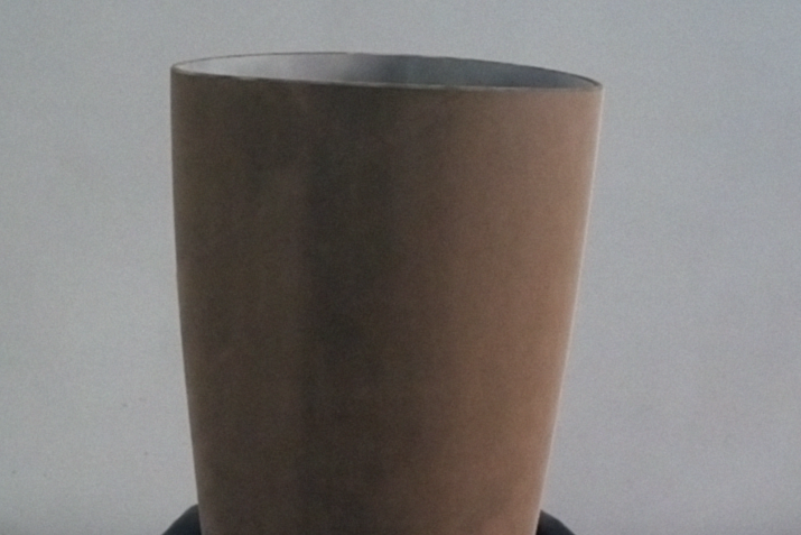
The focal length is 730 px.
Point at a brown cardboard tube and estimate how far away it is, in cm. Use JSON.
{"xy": [409, 180], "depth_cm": 6.2}
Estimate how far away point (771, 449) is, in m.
0.436
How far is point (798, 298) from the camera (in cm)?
39.3
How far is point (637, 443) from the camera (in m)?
0.430
